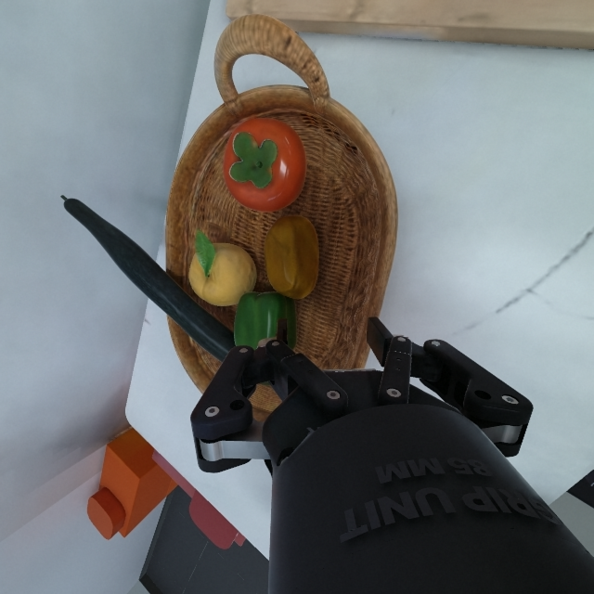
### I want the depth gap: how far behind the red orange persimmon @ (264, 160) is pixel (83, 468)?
~51.3 centimetres.

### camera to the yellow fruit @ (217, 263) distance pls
~29.3 centimetres.

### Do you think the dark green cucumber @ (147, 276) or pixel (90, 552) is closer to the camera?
The dark green cucumber @ (147, 276).

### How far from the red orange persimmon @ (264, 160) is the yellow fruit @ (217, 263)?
~11.8 centimetres.

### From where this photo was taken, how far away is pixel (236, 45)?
~19.0 centimetres.

